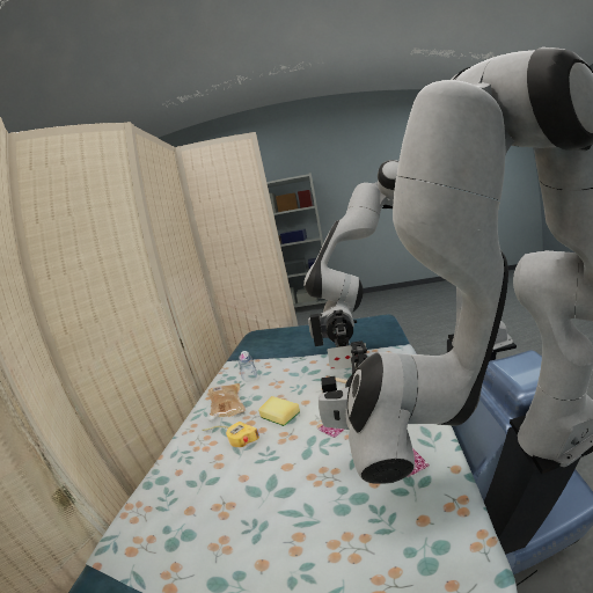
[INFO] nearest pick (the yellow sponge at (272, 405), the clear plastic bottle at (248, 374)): the yellow sponge
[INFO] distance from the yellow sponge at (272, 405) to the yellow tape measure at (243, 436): 13.1 centimeters
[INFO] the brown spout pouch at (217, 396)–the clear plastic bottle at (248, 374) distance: 13.5 centimeters
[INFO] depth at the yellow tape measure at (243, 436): 64.4 centimeters
